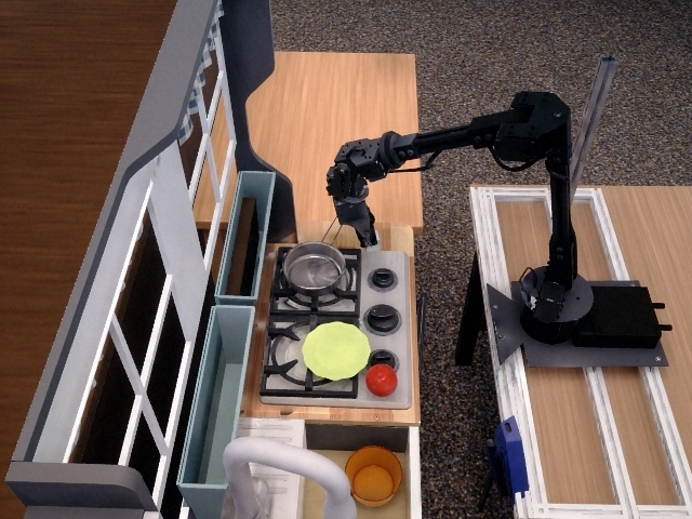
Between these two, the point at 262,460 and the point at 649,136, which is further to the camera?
the point at 649,136

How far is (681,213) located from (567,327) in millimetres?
416

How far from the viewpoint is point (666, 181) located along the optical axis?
211.5 cm

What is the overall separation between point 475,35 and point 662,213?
5.031ft

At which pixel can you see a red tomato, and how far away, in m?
(377, 378), 0.995 m

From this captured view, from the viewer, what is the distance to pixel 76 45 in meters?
1.366

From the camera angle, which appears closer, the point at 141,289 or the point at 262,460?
the point at 262,460

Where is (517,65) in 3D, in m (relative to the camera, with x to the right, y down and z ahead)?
(0.589, -0.668, 2.502)

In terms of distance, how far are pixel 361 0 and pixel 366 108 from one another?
4.701ft

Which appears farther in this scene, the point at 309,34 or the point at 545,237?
the point at 309,34

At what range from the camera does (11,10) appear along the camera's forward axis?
145.0 cm

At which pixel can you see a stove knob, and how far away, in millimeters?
(389, 316), 1092 millimeters

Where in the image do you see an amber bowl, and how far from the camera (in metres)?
(369, 484), 1.043 metres

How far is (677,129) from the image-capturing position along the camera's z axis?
2273 millimetres

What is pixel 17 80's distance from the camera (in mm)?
1293

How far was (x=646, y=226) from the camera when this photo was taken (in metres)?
1.261

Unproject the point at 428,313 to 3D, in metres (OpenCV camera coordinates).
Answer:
(0.205, 0.132, 1.798)

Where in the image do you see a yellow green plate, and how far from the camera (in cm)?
(328, 351), 104.3 cm

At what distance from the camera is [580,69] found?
8.153 ft

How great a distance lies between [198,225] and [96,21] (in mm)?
474

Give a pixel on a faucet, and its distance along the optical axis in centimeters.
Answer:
(334, 489), 71.9 centimeters

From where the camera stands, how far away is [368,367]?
1.053m
